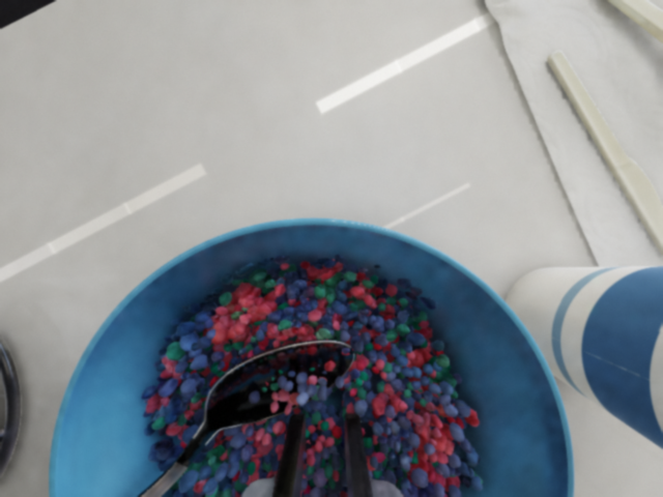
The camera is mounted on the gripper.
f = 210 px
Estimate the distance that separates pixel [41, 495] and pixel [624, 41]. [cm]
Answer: 46.8 cm.
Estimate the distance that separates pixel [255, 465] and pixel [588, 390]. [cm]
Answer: 15.6 cm.
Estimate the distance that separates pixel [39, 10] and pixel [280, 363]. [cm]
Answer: 26.5 cm.
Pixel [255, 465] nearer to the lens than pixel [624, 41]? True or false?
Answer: True.
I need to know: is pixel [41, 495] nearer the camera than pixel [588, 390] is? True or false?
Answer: False.
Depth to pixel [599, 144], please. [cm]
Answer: 13.4 cm.
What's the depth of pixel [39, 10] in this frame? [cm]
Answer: 13.7 cm.
